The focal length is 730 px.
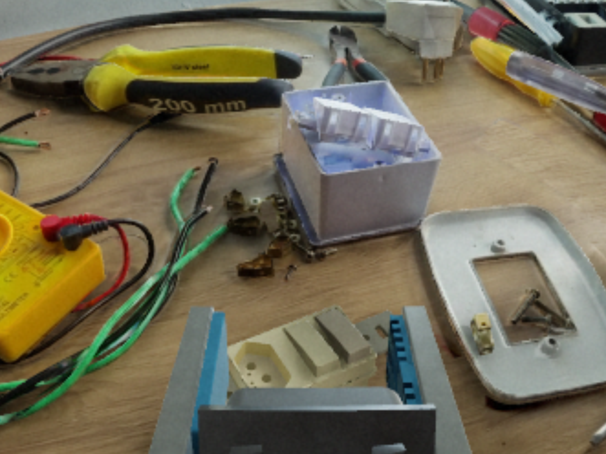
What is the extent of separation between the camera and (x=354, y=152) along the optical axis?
0.408 m

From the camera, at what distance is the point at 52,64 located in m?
0.500

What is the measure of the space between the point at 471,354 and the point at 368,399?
0.824 feet

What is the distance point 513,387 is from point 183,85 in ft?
0.885

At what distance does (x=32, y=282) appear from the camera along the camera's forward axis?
0.327 metres

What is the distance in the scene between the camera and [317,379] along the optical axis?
0.290 meters

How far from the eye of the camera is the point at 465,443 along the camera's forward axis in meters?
0.136

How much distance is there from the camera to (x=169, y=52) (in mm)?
485

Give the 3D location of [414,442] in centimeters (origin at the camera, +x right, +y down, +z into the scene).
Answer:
(1.3, 2.4, 8.0)

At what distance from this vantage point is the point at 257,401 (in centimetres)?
8.9

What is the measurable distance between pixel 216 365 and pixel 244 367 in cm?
14.4

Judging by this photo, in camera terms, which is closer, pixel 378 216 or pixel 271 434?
pixel 271 434

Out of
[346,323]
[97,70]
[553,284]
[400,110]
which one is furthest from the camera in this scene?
[97,70]

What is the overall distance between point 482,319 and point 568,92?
140 millimetres

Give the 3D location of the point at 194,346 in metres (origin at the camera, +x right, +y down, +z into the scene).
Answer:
(-0.025, 0.028, 0.167)

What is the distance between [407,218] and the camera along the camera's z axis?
15.66 inches

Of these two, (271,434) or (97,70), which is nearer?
(271,434)
